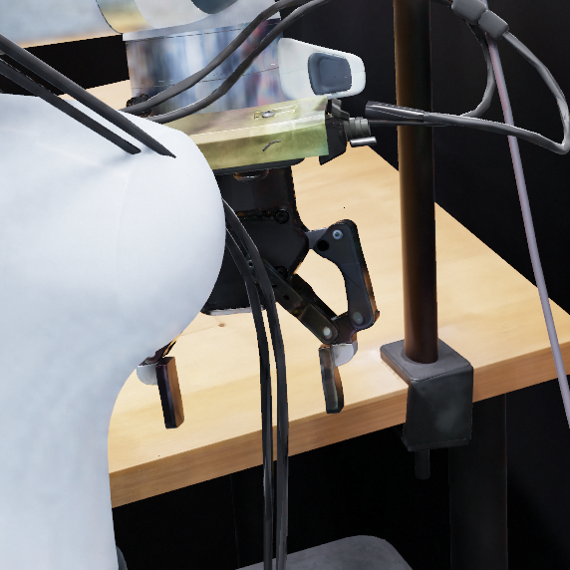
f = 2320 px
Camera-wise, the spot at pixel column 106, row 191 or the spot at pixel column 449, row 97, which is closer?
Answer: the spot at pixel column 106, row 191
Camera-wise, the spot at pixel column 345, row 437 or the spot at pixel column 182, row 157, which is closer?
Answer: the spot at pixel column 182, row 157
Camera-wise, the spot at pixel column 30, row 441 or the spot at pixel column 497, row 9, which is closer?
Answer: the spot at pixel column 30, row 441
Checking: how far is the spot at pixel column 29, row 138 from my camera right now?
Answer: 95.7 centimetres
